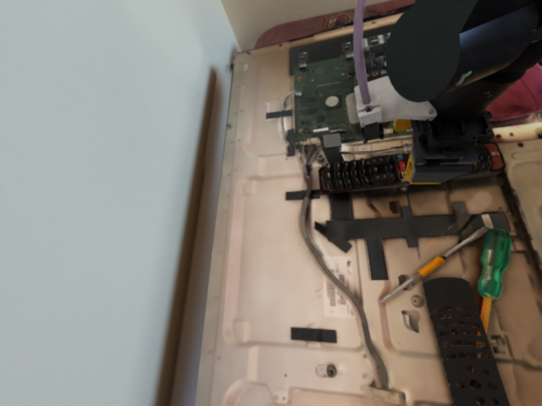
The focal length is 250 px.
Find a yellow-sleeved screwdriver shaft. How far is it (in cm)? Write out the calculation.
Pixel: (421, 273)
Endpoints: (380, 300), (487, 229)
Size in pixels = √((487 - 380)² + (300 - 229)²) = 128 px
Real size ≈ 16.8 cm
Distance from the camera = focal length · real size / size in pixels = 250 · 16.8 / 128 = 32.8 cm
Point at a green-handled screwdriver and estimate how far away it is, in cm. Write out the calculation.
Pixel: (493, 250)
Endpoints: (484, 328), (499, 228)
Size in pixels = √((499 - 484)² + (328 - 228)²) = 101 px
Real size ≈ 12.1 cm
Distance from the camera = focal length · real size / size in pixels = 250 · 12.1 / 101 = 30.0 cm
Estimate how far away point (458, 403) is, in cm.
27.2
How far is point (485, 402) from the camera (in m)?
0.262
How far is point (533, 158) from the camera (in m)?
0.337
